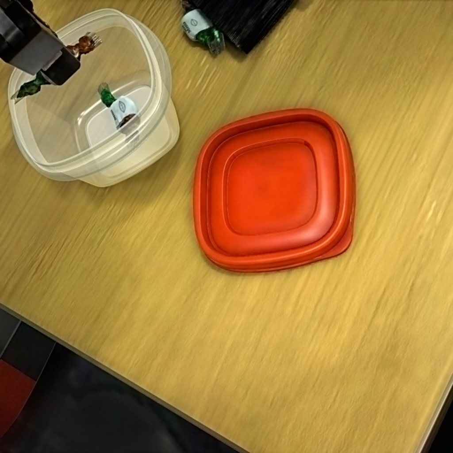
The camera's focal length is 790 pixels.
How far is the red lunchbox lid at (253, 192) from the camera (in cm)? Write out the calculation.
Actual span ≈ 11.4 cm
Edge pixels: (192, 200), (356, 181)
Span in pixels = √((356 - 192)² + (200 - 181)²) = 165 px
Depth = focal length · actual span / span in pixels = 790 · 11.4 / 165 = 54.6 cm
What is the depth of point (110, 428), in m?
0.838
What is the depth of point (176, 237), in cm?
56.3
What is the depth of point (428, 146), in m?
0.514
